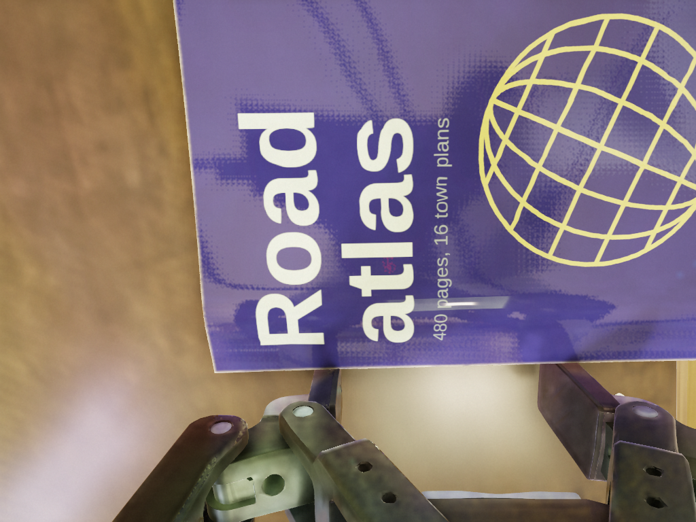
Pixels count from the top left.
distance from fingertips to the spot at (570, 461)?
1: 0.042 meters
2: 0.065 meters
2: 0.065 meters
How far apart sideways are the gripper tips and the spot at (622, 384), and in what direction?
1: left 0.068 meters
2: right 0.068 meters
2: right 0.068 meters
Which side of the fingers is the spot at (584, 478) on, and how far over?
1: right 0.058 meters
2: left 0.058 meters
1: right 0.058 meters
Using the camera on my hand, how far up or down is the spot at (584, 478) from where I point?
1: up 0.046 meters
2: down 0.046 meters
2: down 0.046 meters
